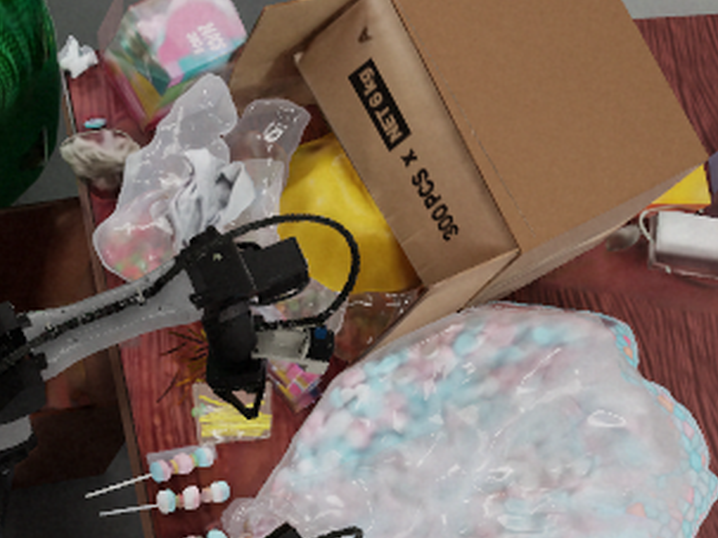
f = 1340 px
> how far between the cardboard box at (468, 88) and the surface at (69, 382)
Reply in plain English.
Around 3.5ft.
> Determine whether the cardboard box at (468, 88) is positioned at a distance of less than 12ft from the camera.
yes
> How much is the distance from the surface at (112, 392) to the surface at (323, 10)? Reply in plain English.
About 2.7ft.
> If I'm looking through this camera, how far away is the surface at (112, 392)? Reply in plain English.
It's 7.4ft away.
> distance camera the surface at (143, 122)
Reply in plain English.
6.4ft or so.
> Checking: how far is the surface at (323, 10) from my camera right now? Reply in plain English.
Its depth is about 6.0ft.
